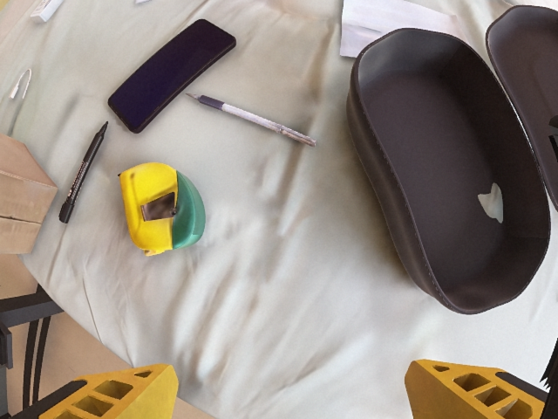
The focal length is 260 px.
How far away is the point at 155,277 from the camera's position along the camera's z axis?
24.8 centimetres

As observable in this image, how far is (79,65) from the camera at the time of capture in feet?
0.924

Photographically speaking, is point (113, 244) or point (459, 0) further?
point (459, 0)

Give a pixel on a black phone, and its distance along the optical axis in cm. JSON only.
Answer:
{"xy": [146, 89], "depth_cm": 26.4}

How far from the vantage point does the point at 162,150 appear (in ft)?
0.871

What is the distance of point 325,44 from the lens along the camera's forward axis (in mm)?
282

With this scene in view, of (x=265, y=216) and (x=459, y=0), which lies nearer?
(x=265, y=216)

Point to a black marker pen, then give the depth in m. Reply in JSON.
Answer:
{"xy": [70, 207], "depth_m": 0.247}

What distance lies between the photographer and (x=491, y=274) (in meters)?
0.235

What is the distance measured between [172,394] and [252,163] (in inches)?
8.67

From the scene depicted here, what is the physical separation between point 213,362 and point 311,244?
0.537 ft

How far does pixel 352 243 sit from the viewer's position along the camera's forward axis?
0.840ft

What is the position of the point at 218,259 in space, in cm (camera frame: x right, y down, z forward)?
(-6.0, 5.0, 25.3)

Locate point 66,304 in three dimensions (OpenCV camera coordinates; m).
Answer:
(-0.273, 0.122, 0.244)

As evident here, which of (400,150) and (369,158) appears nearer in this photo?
(369,158)

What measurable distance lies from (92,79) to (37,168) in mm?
148

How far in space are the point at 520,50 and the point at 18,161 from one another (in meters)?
0.669

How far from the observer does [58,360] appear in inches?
26.79

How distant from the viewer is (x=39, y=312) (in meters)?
0.374

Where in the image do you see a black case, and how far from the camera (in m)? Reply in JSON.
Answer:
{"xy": [431, 184], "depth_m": 0.257}
